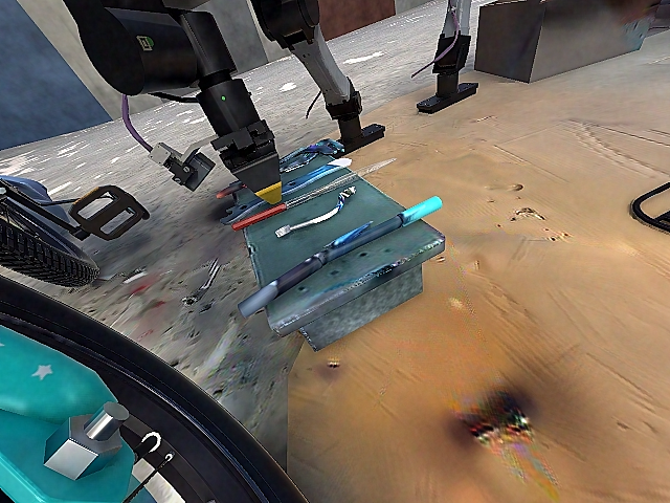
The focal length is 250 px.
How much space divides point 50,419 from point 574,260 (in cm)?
45.1

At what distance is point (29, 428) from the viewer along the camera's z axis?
0.218 feet

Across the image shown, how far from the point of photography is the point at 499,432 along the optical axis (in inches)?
8.43

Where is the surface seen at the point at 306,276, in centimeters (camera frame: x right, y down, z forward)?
(-2.9, 2.5, 24.7)

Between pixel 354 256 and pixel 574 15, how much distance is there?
963mm

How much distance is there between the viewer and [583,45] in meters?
0.699

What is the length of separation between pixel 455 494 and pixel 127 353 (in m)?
0.290

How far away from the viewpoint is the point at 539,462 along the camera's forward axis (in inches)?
7.70

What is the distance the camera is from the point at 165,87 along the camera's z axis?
0.224 metres

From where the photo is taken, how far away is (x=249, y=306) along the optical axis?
23.0 cm

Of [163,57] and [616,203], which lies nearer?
[163,57]

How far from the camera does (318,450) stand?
0.239 m

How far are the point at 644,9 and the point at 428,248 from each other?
105.5cm

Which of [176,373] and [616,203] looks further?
[616,203]

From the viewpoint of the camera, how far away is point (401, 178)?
21.82 inches

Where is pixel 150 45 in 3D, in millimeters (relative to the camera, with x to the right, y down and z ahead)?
(-144, -161, 193)

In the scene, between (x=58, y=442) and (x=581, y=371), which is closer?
(x=58, y=442)
